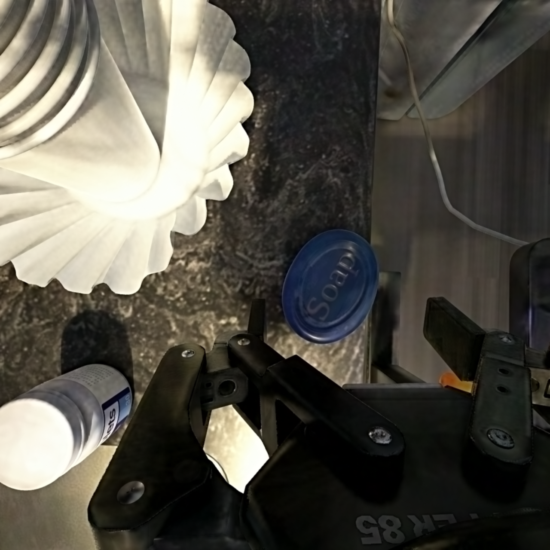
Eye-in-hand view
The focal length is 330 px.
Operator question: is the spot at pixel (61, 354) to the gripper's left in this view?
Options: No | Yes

Yes

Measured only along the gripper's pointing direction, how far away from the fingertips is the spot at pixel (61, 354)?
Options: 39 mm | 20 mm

39 mm

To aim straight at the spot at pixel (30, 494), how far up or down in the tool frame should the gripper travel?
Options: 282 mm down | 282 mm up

282 mm down

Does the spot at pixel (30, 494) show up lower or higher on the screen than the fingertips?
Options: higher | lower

lower

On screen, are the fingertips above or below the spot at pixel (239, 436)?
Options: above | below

above

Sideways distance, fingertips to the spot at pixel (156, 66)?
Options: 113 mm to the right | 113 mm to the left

113 mm to the left

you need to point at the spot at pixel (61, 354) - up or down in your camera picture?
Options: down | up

down

